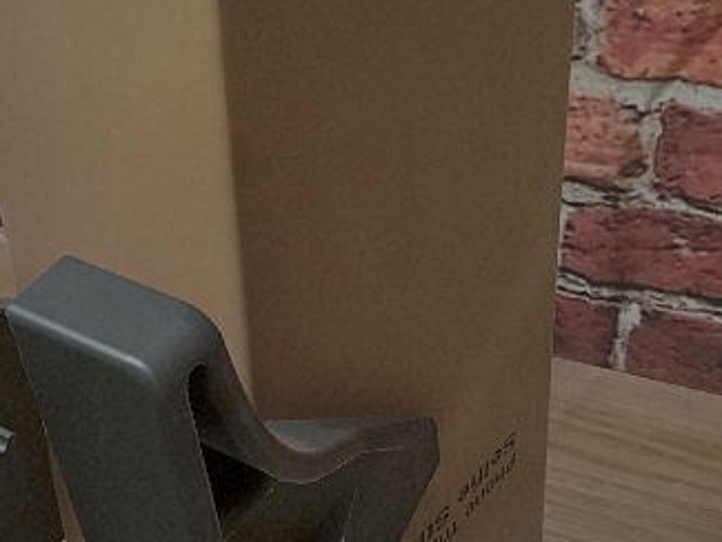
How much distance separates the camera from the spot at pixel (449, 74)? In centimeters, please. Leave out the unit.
20.9
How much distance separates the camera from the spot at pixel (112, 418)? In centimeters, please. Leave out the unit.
13.3
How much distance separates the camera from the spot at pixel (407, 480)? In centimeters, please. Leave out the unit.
23.0
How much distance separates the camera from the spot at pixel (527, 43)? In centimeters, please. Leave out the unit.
22.8
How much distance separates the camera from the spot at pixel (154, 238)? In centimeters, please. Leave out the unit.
18.5
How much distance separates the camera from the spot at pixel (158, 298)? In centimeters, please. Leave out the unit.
13.3
